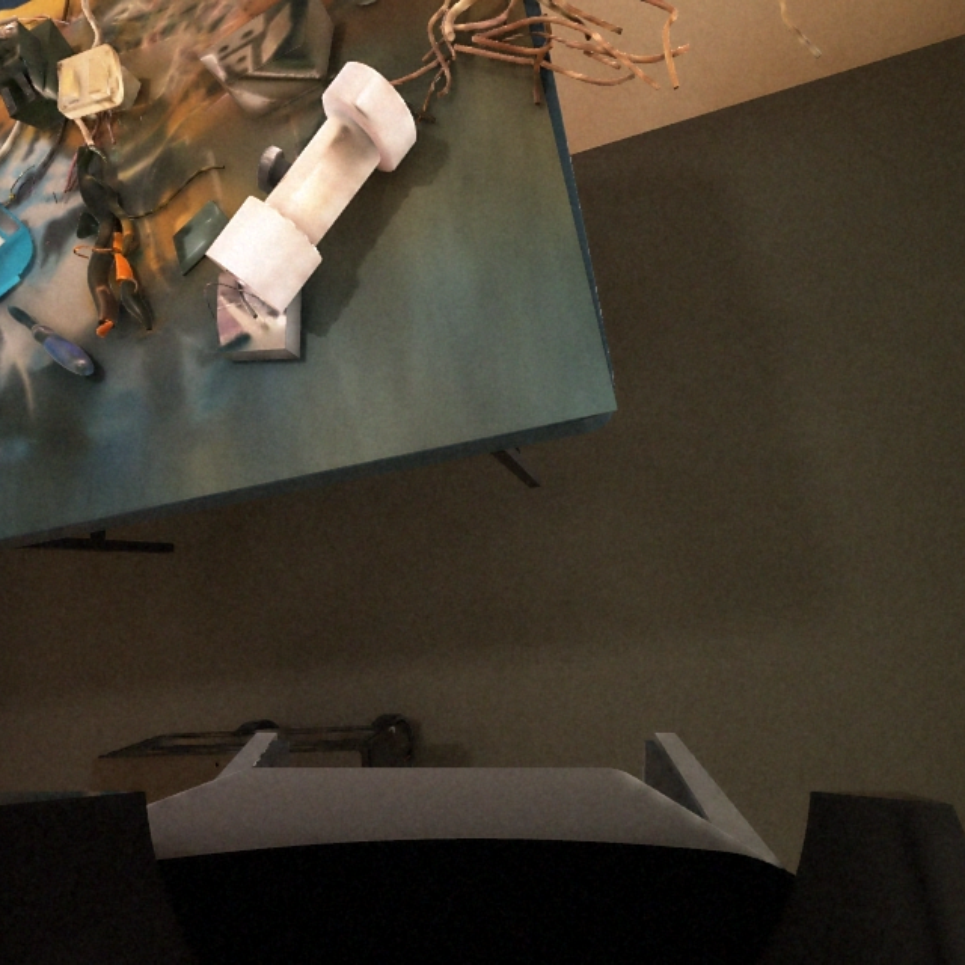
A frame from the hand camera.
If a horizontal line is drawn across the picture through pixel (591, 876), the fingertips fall above it.
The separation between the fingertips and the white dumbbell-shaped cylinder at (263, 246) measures 0.410 m.
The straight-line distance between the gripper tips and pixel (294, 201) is 0.434 m.
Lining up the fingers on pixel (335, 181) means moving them 0.111 m left and 0.280 m up.
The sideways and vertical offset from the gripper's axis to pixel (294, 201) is 0.141 m left and 0.261 m up.
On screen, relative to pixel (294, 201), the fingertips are lower.
